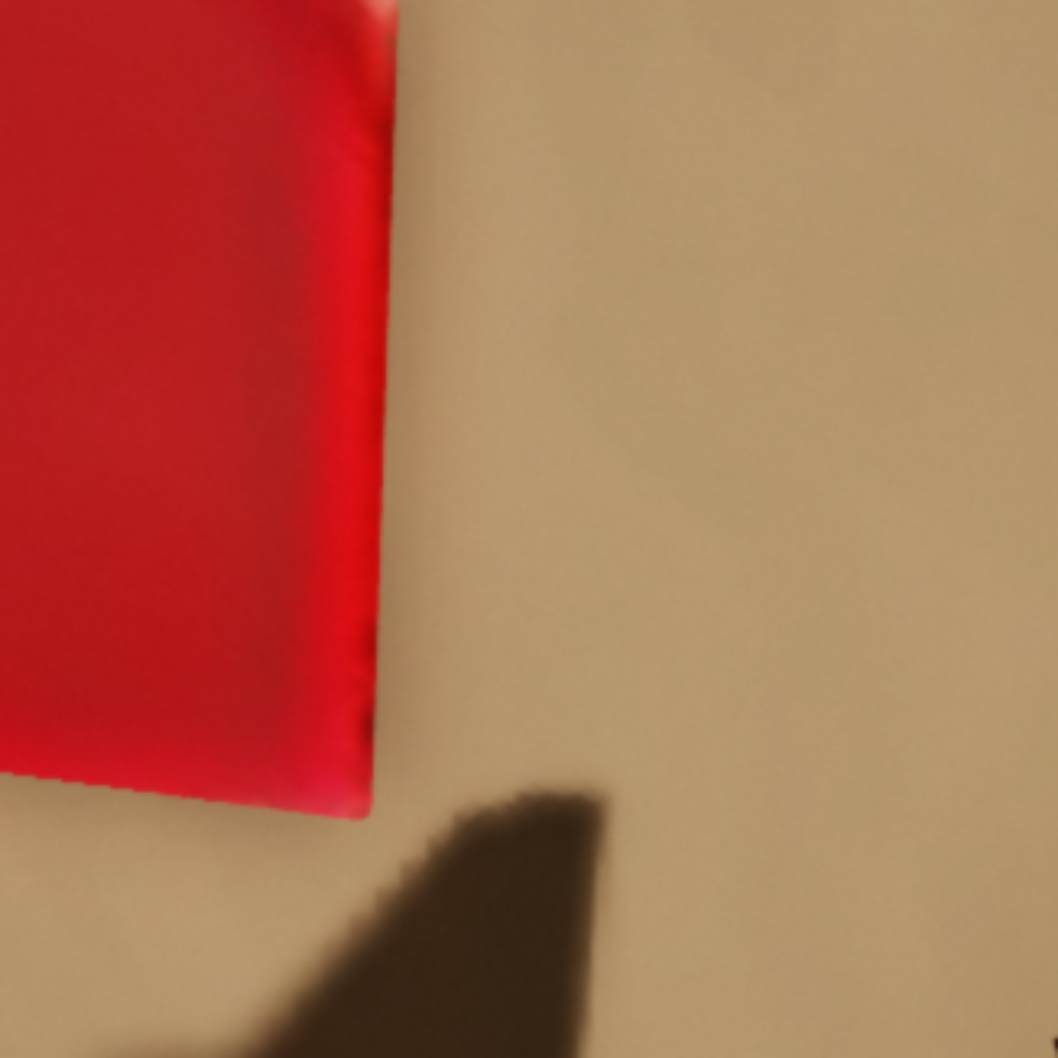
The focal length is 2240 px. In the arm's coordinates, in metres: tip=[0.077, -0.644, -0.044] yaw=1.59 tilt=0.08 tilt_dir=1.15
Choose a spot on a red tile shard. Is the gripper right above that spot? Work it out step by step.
Red tile shard: pixel (150, 556)
Going straight down, the gripper lands at: (125, 609)
Offset right in the picture ~ 0.001 m
Offset up in the picture ~ 0.002 m
Picture right, in the arm's axes = (cos(yaw), sin(yaw)) = (cos(1.59), sin(1.59)) = (-0.019, 1.000)
Picture up, in the arm's axes = (-sin(yaw), cos(yaw)) = (-1.000, -0.019)
Move = offset right * picture right + offset up * picture up = 0.001 * (-0.019, 1.000) + 0.002 * (-1.000, -0.019) = (-0.002, 0.001) m
New position = tip + move = (0.077, -0.644) + (-0.002, 0.001) = (0.075, -0.643) m
Distance to move = sqrt((-0.002)**2 + 0.001**2) = 0.002 m
Lined up (within 0.02 m)? 0.002 < 0.02, so yes
